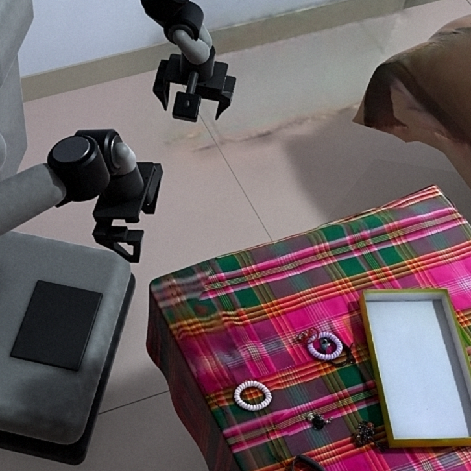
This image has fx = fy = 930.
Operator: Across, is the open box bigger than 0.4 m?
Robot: no
